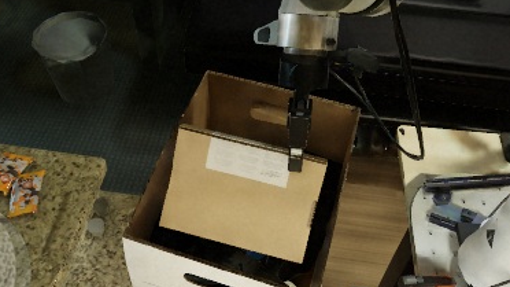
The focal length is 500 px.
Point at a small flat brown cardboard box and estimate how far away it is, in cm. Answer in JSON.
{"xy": [257, 209], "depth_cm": 76.4}
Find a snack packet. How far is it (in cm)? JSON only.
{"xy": [22, 188], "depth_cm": 96.6}
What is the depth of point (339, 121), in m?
0.99
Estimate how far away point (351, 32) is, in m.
1.65
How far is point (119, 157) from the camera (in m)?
2.22
